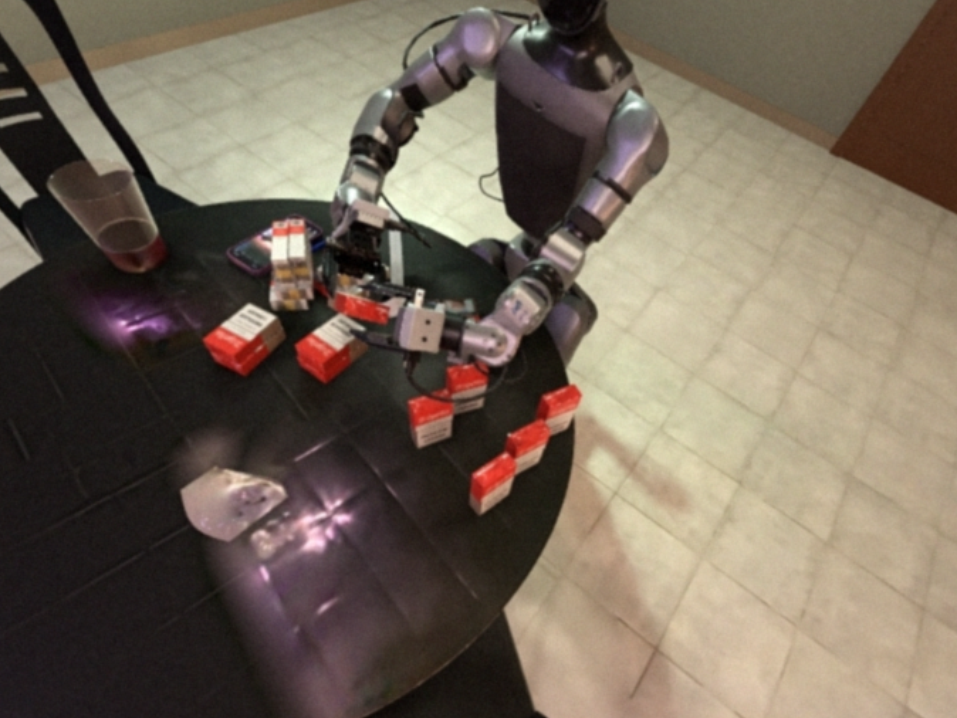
distance from the glass located at [90, 185] to the cigarette pack located at [531, 450] is roughly 31.4 in
A gripper closing on the glass needs an opening of about 4.0 in.
Going straight from the plastic chair located at [30, 144] to the translucent wrapper scrap located at [230, 495] covers 52.5 in.
The range from the camera to the translucent wrapper scrap is 23.6 in.
